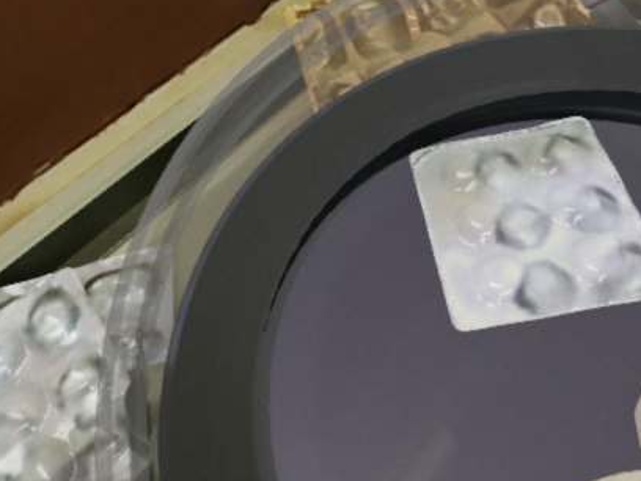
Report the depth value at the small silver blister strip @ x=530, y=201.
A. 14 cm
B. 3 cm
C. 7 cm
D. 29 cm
A.
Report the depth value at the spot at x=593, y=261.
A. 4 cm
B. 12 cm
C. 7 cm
B.
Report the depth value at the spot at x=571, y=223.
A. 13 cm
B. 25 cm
A.
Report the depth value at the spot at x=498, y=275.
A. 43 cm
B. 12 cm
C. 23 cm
B.
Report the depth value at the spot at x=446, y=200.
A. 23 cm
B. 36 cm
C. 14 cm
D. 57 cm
C.
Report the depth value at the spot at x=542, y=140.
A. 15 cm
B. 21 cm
A.
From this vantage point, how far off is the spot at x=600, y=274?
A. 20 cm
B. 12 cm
B.
